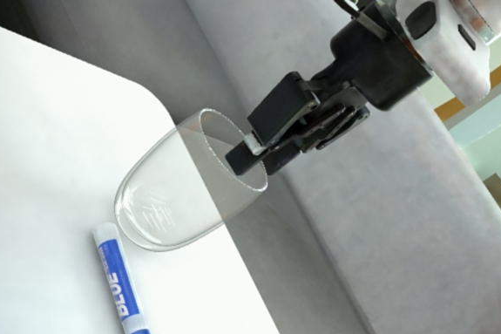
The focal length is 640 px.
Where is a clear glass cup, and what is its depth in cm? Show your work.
Position in the image: (185, 167)
Opposite edges: (154, 144), (217, 228)
Apparent size = √((217 - 154)² + (228 - 144)²) = 105 px
Actual size ≈ 8.3 cm
Depth = focal length · actual size / apparent size = 640 · 8.3 / 105 = 50.6 cm
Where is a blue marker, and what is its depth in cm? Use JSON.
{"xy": [111, 248], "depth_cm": 48.6}
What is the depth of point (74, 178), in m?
0.526
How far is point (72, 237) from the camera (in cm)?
48.1
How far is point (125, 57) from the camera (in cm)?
123.1
